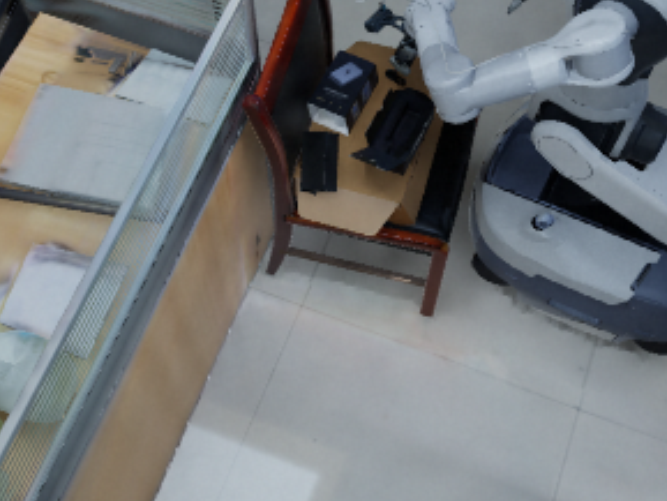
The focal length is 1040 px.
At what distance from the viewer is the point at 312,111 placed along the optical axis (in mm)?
2526

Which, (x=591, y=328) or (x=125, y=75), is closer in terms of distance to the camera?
(x=125, y=75)

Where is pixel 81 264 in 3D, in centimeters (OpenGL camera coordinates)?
(-51.1, -2.8, -212.5)

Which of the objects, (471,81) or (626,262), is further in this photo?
(626,262)

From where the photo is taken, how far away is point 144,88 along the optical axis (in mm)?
2313

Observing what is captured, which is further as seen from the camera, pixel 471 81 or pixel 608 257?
pixel 608 257

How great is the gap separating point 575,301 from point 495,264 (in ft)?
0.749

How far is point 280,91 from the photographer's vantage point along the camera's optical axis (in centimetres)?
223.5

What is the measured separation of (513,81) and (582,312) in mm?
943

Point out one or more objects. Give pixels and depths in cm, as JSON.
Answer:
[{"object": "dark printed retail box", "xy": [338, 100], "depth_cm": 248.1}, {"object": "wooden chair", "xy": [298, 31], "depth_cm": 229.5}, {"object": "black box", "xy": [395, 153], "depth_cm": 245.5}]

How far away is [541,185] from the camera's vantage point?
2.828 metres

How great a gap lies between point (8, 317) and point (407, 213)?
3.088ft

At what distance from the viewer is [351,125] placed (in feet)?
8.267

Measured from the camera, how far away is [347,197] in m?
2.457

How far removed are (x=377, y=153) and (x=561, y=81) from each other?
21.33 inches

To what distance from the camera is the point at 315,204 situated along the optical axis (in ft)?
8.084

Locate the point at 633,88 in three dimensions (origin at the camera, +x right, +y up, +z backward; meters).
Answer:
(0.664, 0.357, -2.279)

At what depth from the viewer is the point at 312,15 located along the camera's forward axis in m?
2.399
